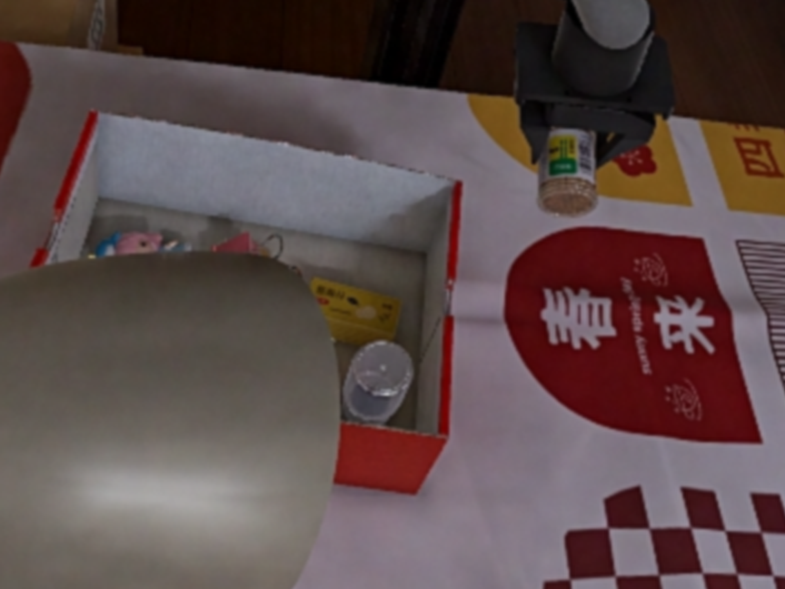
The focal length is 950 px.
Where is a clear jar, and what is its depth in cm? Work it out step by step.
Location: (372, 378)
Endpoints: (365, 420), (390, 342)
Size in pixels = sqrt((390 - 365)**2 + (420 - 342)**2) = 82 px
Physical size ~ 5.7 cm
Distance = focal length * physical size / size in pixels = 950 * 5.7 / 82 = 66.0 cm
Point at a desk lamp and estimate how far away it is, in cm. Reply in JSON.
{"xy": [192, 487], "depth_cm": 26.2}
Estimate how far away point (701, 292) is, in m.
0.846
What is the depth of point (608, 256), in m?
0.845
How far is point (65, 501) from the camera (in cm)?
24.8
